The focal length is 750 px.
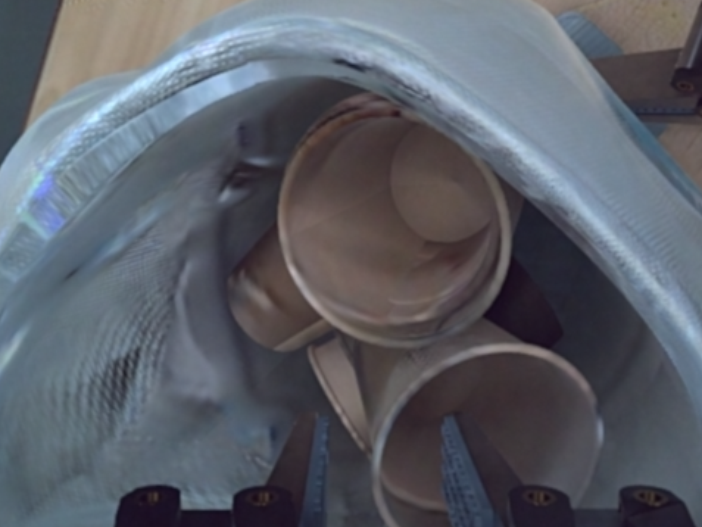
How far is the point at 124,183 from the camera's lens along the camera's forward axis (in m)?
0.200

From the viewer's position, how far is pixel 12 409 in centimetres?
25.0

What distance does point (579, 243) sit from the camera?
160 millimetres

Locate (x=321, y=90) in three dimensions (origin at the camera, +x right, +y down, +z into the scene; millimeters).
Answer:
(-11, -62, 266)

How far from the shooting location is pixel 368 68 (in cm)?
14.9

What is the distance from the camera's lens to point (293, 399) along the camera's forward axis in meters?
0.358

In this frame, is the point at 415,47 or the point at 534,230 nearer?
the point at 415,47

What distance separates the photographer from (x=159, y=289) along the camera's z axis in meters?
0.312

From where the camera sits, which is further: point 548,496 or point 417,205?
point 417,205

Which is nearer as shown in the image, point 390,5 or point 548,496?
point 548,496

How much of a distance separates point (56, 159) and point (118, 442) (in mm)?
130

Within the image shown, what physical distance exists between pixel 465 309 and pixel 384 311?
0.030 m

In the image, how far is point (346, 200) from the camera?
0.261m

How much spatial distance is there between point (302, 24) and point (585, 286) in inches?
8.47

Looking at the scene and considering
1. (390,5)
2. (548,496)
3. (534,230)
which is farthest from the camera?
(534,230)

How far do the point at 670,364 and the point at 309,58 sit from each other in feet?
0.437

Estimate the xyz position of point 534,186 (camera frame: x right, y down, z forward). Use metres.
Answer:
(0.037, -0.015, 0.149)

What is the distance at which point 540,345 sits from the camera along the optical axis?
32.0 centimetres

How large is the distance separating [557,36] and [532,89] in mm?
50

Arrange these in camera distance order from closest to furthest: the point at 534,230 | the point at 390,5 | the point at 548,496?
the point at 548,496 < the point at 390,5 < the point at 534,230

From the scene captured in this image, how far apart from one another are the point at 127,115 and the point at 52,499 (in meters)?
0.142

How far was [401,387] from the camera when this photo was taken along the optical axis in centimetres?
21.9

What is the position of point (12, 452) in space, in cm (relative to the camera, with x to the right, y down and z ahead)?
(-11.1, 6.2, 24.8)
